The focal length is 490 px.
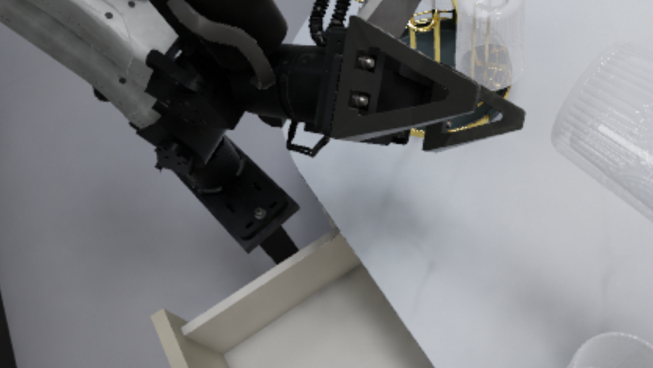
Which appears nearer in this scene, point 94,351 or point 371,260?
point 371,260

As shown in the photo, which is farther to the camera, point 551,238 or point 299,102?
point 551,238

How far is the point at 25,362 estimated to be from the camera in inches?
39.98

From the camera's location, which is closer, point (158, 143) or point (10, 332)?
point (158, 143)

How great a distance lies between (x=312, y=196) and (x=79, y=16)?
705 millimetres

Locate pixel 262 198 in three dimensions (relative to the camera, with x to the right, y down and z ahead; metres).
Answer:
(-0.073, 0.017, 0.598)

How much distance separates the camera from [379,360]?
64.8cm

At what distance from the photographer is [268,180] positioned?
0.608 meters

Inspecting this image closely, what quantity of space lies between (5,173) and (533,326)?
4.169 feet

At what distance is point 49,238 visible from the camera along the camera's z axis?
1.154 metres

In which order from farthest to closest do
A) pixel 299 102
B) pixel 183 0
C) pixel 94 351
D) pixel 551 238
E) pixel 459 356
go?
1. pixel 94 351
2. pixel 551 238
3. pixel 459 356
4. pixel 299 102
5. pixel 183 0

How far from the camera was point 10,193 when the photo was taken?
1247mm

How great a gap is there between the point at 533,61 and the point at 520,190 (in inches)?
7.99

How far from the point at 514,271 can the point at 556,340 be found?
0.080m

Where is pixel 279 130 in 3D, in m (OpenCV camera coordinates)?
(-0.104, -0.124, 1.168)

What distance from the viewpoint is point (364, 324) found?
0.677 m

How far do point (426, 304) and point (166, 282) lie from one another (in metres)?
0.674

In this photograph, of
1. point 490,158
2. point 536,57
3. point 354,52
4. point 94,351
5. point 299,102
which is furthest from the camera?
point 94,351

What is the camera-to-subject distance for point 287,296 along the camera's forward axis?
2.218 ft

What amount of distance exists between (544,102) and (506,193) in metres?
0.145

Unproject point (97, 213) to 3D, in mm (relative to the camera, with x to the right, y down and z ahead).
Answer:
(-496, 66, 1160)

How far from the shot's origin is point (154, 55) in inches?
15.10

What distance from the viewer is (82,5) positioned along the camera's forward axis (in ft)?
1.230
